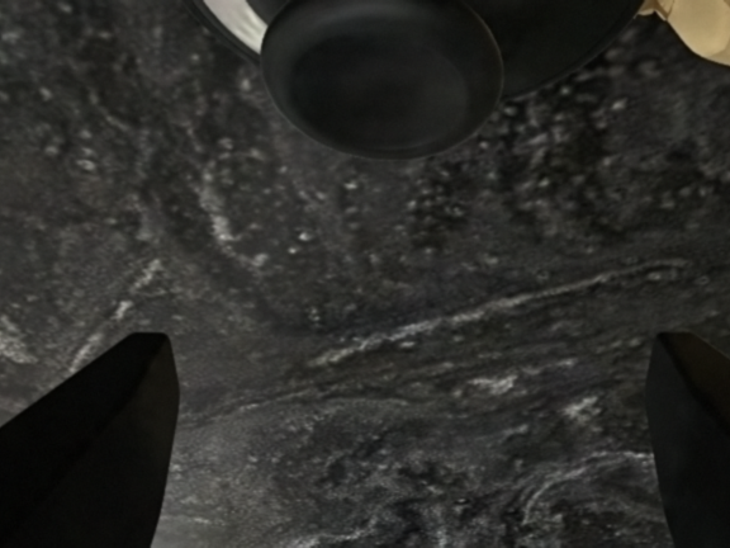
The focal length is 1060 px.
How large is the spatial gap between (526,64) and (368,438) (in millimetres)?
178

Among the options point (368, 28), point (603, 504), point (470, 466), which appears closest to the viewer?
point (368, 28)

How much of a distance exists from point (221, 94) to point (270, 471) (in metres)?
0.167

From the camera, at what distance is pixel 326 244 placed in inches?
9.93

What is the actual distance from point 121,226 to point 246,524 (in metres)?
0.167

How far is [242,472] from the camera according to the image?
34.8 centimetres

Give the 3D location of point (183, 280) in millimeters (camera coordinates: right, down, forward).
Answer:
(-45, 2, 264)

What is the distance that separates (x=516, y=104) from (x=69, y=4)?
89mm

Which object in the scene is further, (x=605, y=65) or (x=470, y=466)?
(x=470, y=466)

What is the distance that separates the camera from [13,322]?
279 millimetres

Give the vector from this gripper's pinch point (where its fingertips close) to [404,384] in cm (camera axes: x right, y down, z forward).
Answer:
(0.6, 2.3, 18.6)

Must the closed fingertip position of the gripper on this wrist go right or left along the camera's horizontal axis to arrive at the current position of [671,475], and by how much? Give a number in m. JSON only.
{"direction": "right", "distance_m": 0.026}

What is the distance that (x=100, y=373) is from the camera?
0.344 feet

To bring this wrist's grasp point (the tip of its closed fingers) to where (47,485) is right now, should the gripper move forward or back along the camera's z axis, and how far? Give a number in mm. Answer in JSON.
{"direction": "back", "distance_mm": 33}

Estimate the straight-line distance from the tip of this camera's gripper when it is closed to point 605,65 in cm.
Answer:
11.1

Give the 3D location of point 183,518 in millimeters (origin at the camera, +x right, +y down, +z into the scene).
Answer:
(-64, 86, 376)

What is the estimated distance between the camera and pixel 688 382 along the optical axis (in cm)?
10.1

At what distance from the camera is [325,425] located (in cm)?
32.3

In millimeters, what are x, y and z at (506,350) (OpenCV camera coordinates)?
(39, 21, 290)

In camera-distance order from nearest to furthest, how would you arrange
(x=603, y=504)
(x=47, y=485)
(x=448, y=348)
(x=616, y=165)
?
(x=47, y=485) → (x=616, y=165) → (x=448, y=348) → (x=603, y=504)

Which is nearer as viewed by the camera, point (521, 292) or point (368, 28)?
point (368, 28)

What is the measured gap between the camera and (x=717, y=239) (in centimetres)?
25.0

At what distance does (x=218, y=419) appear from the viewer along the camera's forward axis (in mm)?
319

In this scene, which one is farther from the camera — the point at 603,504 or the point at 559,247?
the point at 603,504

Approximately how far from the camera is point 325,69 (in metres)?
0.143

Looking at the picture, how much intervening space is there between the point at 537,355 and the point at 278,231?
87 millimetres

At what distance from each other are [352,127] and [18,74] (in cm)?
8.9
